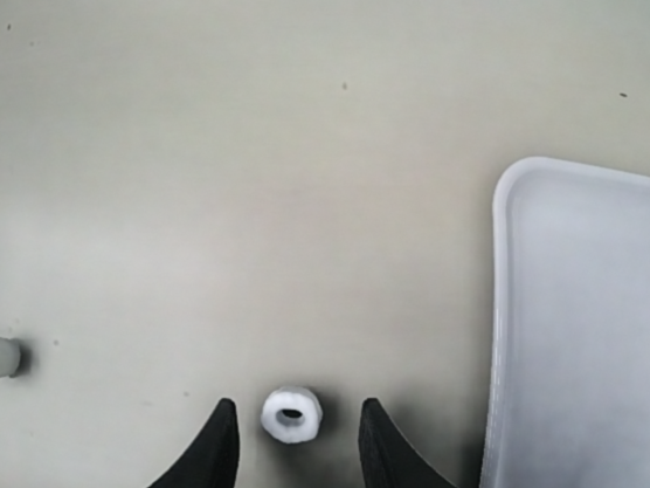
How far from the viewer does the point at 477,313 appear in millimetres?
171

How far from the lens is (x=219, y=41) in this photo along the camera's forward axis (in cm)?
20.2

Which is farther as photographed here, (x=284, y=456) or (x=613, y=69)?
(x=613, y=69)

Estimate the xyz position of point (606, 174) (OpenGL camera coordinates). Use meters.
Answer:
(0.141, 0.032, -0.177)

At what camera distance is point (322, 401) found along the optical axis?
15.9 centimetres

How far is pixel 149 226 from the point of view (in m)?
0.174

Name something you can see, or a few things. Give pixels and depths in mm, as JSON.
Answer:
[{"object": "hollow cylinder", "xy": [297, 401], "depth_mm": 136}]

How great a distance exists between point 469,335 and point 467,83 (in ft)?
0.414

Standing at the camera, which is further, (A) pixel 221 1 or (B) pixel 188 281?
(A) pixel 221 1

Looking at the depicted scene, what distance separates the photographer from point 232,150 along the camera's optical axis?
0.608 feet

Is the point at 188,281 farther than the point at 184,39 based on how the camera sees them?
No

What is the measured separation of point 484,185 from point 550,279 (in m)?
0.053

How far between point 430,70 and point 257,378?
0.170 metres

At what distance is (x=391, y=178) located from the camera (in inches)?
7.29

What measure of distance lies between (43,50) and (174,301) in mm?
181

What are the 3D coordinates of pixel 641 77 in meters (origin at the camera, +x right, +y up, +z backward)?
(0.217, 0.106, -0.216)

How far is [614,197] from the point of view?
0.182 meters

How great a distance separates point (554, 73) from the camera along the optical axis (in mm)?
209
